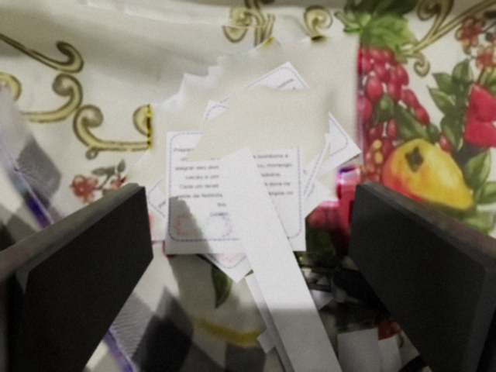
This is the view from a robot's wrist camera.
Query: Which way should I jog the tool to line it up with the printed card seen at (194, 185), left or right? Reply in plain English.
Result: With the gripper as reference, the printed card seen at (194, 185) sits to the left.
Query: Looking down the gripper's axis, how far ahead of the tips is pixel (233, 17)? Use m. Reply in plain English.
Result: To be level with pixel (233, 17), the gripper must still advance 0.052 m.
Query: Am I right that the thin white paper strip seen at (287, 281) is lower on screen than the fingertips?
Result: Yep.
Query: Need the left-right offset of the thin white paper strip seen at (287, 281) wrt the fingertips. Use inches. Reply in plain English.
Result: The TCP must translate sideways to align with the thin white paper strip seen at (287, 281), by 0.6 in right.
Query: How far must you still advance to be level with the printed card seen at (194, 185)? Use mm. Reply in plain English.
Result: The approach depth from the fingertips to the printed card seen at (194, 185) is about 24 mm.
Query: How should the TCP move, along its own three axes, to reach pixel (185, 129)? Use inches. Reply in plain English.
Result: Measured from the fingertips in the gripper's frame, pixel (185, 129) lies 1.2 in left, 1.2 in up and 1.5 in forward.
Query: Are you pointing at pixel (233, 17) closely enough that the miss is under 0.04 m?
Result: Nope.
